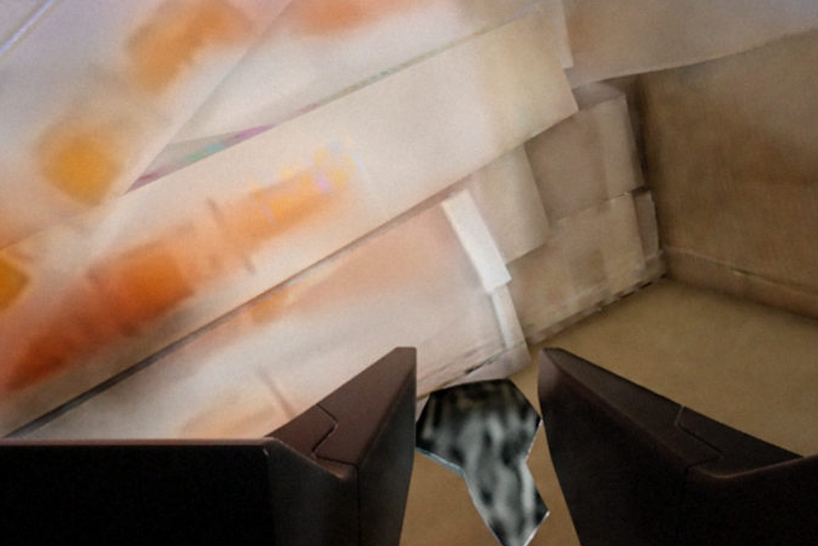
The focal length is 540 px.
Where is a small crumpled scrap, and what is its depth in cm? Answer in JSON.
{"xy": [495, 473], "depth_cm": 10.0}
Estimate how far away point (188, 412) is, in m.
0.174
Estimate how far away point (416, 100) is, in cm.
20.0
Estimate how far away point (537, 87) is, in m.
0.225
